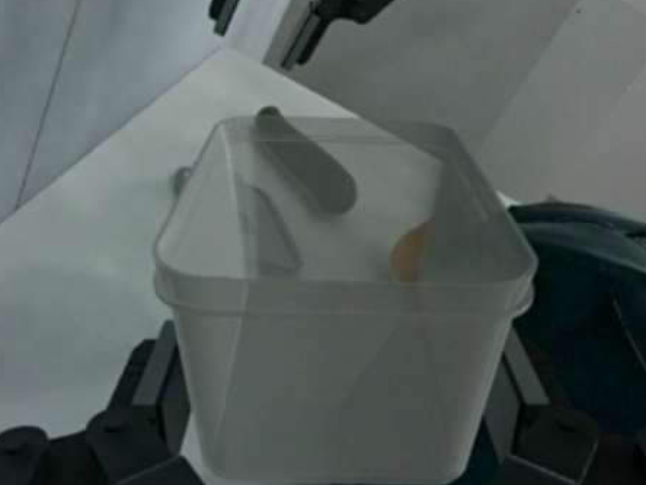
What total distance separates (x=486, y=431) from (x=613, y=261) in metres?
0.085

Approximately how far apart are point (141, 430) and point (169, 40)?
1.760 ft

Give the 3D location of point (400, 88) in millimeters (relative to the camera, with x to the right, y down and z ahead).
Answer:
(237, -469, 1994)

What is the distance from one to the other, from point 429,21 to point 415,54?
100 mm

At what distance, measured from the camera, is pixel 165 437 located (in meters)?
0.140

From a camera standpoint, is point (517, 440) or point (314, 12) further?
point (314, 12)

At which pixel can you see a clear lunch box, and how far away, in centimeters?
(380, 278), 25.3 centimeters

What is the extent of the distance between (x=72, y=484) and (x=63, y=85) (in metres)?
0.312

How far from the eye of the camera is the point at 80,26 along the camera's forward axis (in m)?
0.368

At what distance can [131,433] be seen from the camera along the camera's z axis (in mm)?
127

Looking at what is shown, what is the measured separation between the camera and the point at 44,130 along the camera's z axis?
1.273 feet

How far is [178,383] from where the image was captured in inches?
5.98

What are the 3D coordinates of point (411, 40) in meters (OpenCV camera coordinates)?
(0.259, -0.594, 1.932)

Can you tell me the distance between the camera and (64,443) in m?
0.131

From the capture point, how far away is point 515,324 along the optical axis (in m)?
0.258

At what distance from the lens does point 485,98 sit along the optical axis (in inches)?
78.31
